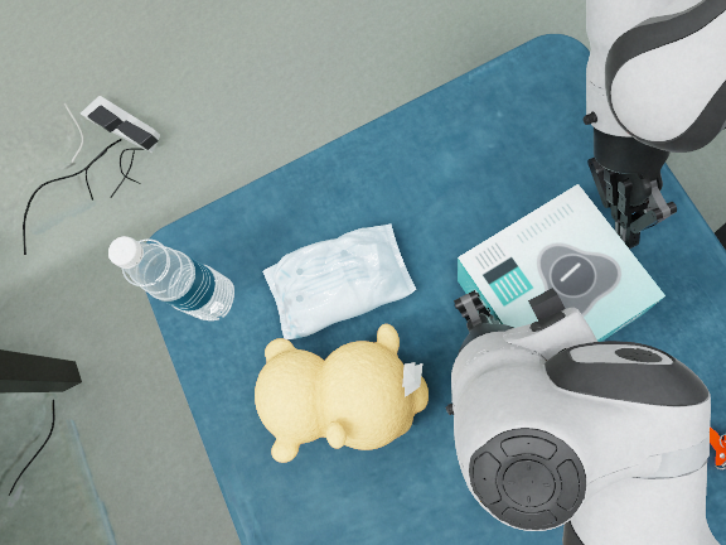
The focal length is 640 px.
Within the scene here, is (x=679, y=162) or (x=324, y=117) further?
(x=324, y=117)

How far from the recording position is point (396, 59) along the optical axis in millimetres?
1754

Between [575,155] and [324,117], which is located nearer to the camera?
[575,155]

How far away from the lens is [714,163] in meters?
1.519

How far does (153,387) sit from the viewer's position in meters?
1.644

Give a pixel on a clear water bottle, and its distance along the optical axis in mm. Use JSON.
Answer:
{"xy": [207, 290], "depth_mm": 804}

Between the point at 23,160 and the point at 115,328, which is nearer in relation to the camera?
the point at 115,328

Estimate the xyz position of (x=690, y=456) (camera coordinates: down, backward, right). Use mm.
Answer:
(121, -404, 215)

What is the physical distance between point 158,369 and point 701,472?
1.451m

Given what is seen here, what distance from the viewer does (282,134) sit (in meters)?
1.759

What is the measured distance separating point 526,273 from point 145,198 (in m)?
1.347

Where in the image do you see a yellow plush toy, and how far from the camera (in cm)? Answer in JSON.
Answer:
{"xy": [371, 408], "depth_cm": 70.0}

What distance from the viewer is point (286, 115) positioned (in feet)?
5.814

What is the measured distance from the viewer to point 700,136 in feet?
1.418

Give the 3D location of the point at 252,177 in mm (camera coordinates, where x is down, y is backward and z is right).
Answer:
(-257, -1743, -295)

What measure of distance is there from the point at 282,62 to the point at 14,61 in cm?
83.4

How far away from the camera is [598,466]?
0.381 m

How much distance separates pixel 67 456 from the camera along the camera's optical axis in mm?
1641

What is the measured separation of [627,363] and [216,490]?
4.371 ft

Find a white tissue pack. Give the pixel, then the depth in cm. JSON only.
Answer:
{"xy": [348, 274], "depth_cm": 79.0}
